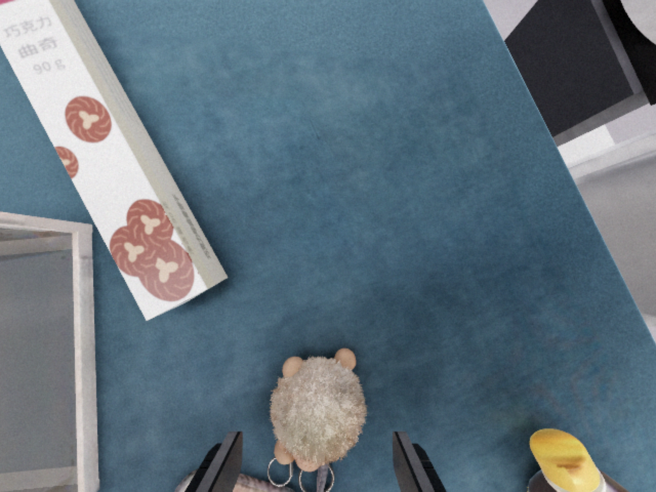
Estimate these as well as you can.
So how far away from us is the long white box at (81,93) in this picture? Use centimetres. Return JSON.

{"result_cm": 15.2}

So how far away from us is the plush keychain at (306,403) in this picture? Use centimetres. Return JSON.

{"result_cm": 14.3}

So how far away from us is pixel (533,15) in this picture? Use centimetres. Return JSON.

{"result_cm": 26.5}

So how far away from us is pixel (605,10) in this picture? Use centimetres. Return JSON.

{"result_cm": 22.1}

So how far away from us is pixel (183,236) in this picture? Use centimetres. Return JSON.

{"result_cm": 15.7}

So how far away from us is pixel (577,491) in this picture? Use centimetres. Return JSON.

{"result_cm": 15.0}

